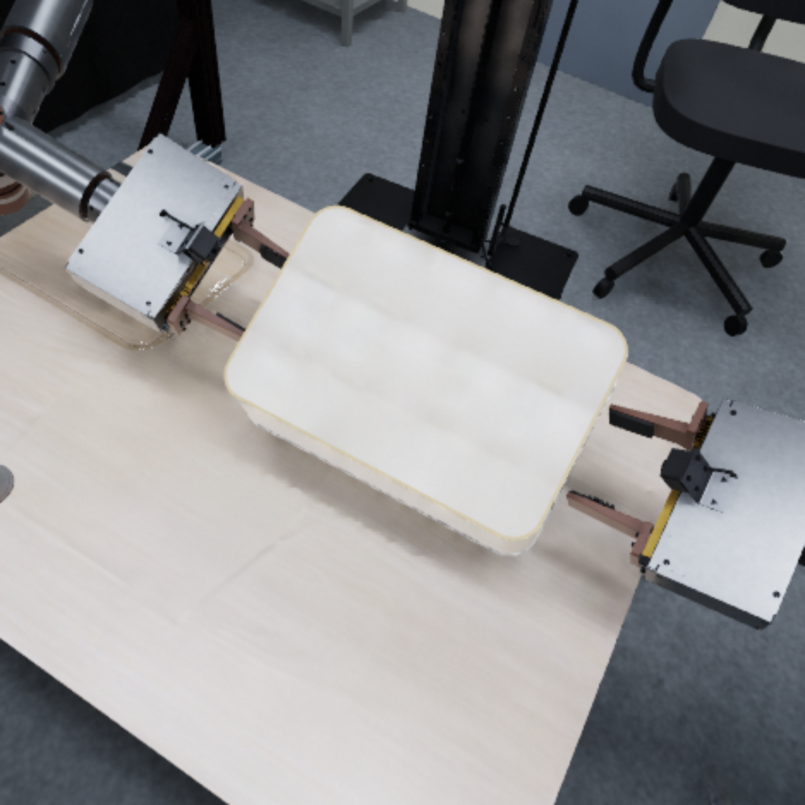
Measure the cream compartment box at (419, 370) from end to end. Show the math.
Actual span ≈ 28.3 cm
Edge pixels: (267, 291), (580, 453)
Span in the image = sqrt((580 - 267)^2 + (453 - 291)^2) = 352 px
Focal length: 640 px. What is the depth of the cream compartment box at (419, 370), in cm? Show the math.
Distance from the camera = focal length * actual span / span in the image = 640 * 28.3 / 352 = 51.5 cm
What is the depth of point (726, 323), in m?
1.738
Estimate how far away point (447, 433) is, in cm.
49.2
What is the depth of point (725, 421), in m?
0.473
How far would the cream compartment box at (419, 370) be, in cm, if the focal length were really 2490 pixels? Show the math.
Distance from the camera = focal length * actual span / span in the image = 2490 * 28.3 / 352 = 200.2 cm
